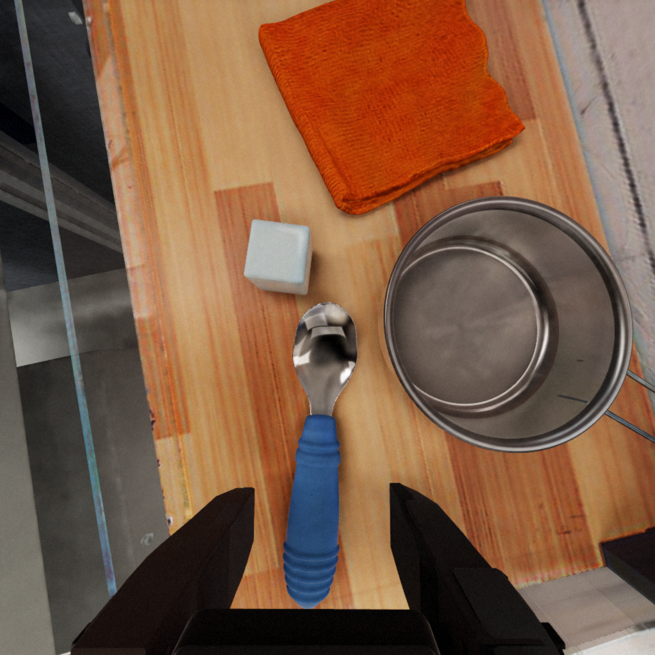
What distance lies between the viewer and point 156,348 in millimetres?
108

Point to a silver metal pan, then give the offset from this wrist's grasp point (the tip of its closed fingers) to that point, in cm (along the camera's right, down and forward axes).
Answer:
(516, 318), offset (10.0, -7.6, 2.8)

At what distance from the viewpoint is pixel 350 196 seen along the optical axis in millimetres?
106

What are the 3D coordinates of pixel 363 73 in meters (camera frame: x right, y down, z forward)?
(0.018, -0.131, 0.113)

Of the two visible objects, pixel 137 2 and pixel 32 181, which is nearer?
pixel 137 2

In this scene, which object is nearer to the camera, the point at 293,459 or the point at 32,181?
the point at 293,459

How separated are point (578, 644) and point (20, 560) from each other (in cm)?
28.0

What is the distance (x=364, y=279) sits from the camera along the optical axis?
0.371ft

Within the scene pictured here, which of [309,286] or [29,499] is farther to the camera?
[29,499]

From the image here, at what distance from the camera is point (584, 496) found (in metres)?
0.110

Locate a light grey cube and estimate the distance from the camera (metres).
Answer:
(290, 254), 0.089 metres

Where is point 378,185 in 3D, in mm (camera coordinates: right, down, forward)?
(25, -71, 109)

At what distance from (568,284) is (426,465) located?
0.351ft

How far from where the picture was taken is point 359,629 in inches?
0.92

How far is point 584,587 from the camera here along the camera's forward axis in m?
0.102

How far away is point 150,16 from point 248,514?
0.248 meters

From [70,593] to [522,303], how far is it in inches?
21.63

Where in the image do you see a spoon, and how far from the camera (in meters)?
(316, 469), 0.092 meters

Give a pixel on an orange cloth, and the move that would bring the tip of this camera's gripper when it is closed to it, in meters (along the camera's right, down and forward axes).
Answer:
(346, 93), offset (0.012, -0.192, 0.027)

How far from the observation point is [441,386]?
0.110 m

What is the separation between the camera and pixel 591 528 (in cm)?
10.9
